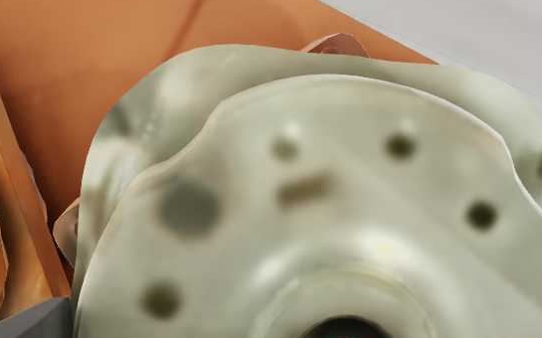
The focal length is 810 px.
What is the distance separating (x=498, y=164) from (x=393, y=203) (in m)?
0.015

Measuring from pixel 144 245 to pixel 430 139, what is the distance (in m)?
0.040

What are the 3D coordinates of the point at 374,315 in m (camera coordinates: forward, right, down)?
(0.103, 0.013, 0.018)

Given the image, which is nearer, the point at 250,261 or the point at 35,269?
the point at 250,261

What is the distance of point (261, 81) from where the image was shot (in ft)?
0.409

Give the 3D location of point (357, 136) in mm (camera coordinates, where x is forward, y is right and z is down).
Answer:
(105, 11, -4)

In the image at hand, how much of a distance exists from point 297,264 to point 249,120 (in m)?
0.020

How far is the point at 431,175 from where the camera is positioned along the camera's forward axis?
0.106 metres

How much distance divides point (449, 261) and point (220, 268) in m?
0.030

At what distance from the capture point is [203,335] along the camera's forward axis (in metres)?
0.106

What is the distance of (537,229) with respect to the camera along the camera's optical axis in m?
0.108

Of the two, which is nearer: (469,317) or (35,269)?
(469,317)

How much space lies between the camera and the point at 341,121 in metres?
0.105

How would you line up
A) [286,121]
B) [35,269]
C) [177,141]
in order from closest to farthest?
[286,121], [177,141], [35,269]

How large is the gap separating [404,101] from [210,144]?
2.6cm

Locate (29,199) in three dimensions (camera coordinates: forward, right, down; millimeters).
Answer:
(172, -52, 7)

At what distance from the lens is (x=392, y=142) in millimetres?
106

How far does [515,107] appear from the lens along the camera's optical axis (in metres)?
0.128

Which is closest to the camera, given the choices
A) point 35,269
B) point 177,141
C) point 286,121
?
point 286,121

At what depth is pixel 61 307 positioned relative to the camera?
0.107 m

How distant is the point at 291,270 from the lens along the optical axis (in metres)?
0.106

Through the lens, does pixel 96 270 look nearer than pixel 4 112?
Yes

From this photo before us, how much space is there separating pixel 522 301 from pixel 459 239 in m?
0.012
